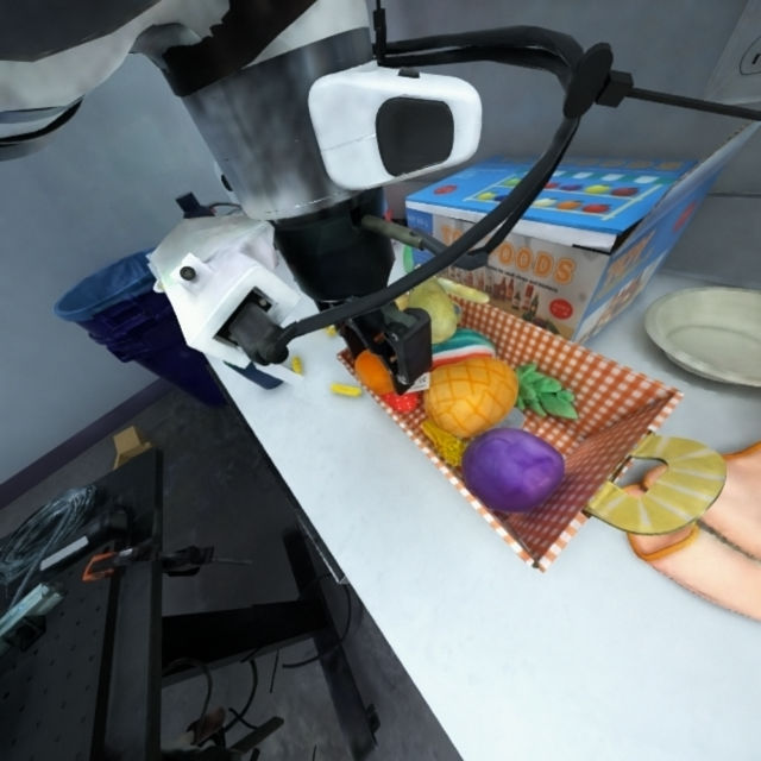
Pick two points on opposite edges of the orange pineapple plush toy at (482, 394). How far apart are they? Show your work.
True size ≈ 13.5 cm
Endpoints: (424, 404), (559, 382)
Apparent size = sqrt((559 - 424)^2 + (404 - 382)^2) = 137 px
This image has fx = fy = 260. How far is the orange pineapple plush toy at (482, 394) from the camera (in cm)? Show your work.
Distance = focal length * true size / apparent size = 260 * 13.5 / 137 = 25.6 cm
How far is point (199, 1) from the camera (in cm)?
7.4
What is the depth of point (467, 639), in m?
0.215
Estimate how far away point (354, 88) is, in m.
0.096
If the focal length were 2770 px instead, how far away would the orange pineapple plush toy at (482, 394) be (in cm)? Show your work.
Distance = focal length * true size / apparent size = 2770 * 13.5 / 137 = 273.0 cm
